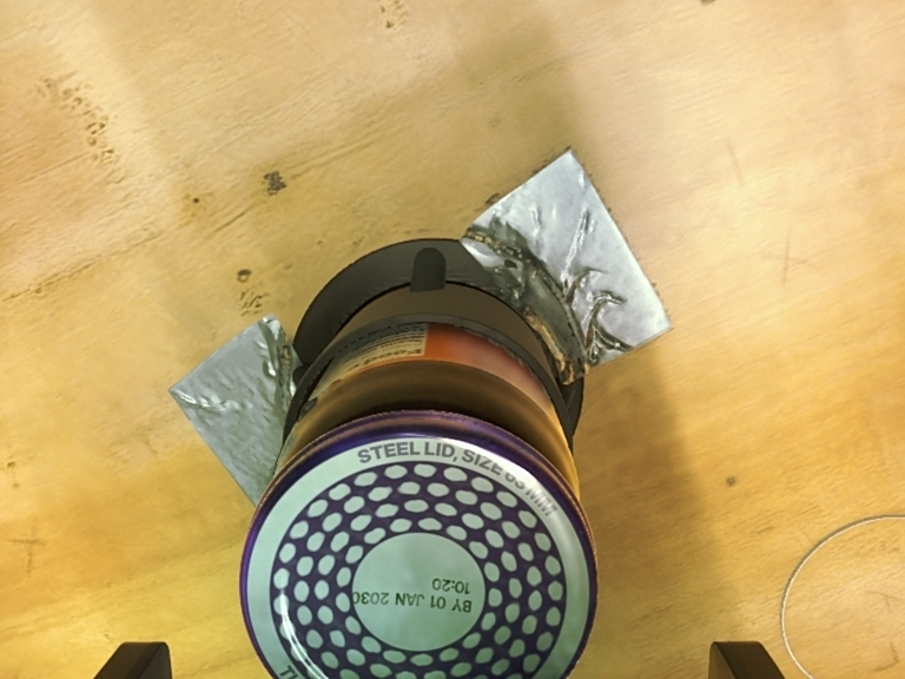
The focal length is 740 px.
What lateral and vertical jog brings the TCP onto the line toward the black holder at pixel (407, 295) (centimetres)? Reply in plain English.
1.2 cm left and 4.5 cm up in the end effector's frame.
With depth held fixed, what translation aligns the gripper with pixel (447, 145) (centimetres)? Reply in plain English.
Shift 0.0 cm right and 9.1 cm up.
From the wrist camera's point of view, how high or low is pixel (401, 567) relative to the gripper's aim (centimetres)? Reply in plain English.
Shift 1.0 cm up to line up.
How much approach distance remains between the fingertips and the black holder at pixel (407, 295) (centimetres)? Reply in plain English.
Looks like 10.7 cm.
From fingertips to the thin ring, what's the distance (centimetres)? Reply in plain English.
It's 21.5 cm.
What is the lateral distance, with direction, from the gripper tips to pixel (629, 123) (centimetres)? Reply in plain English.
Should be 6.1 cm right.
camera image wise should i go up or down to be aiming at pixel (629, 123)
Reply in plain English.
Head up to aim at pixel (629, 123).
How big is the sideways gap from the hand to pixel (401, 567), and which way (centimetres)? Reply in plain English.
For pixel (401, 567): 0.7 cm left.
